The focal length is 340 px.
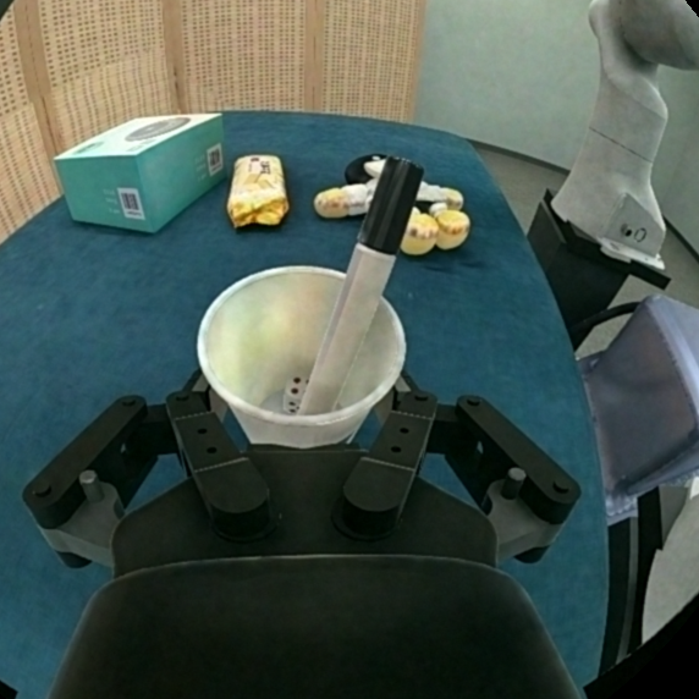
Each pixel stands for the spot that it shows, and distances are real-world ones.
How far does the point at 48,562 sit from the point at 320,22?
4.661 feet

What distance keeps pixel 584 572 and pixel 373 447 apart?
19.6 centimetres

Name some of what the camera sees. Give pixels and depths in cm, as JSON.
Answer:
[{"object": "yellow snack packet", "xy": [254, 185], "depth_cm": 32.6}, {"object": "white marker", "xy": [337, 339], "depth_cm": 13.1}]

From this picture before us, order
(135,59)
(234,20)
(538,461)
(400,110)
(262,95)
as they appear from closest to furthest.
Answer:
(538,461), (135,59), (234,20), (262,95), (400,110)

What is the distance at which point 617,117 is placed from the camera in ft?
0.861

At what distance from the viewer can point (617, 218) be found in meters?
0.338

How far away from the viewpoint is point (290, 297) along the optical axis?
151 millimetres

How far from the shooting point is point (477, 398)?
0.369 feet

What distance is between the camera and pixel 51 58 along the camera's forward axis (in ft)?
1.112

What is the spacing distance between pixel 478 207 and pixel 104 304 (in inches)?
18.04

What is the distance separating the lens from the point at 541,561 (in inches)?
5.96

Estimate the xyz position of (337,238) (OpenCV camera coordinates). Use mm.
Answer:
(-10, -109, 323)

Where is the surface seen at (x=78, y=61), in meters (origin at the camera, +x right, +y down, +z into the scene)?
(-0.663, -0.714, 0.414)

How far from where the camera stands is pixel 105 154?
0.237m

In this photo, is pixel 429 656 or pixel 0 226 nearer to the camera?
pixel 429 656

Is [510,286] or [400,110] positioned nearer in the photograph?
[510,286]

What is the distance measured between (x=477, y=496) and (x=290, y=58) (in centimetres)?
131.4

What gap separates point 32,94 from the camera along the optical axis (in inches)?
13.83
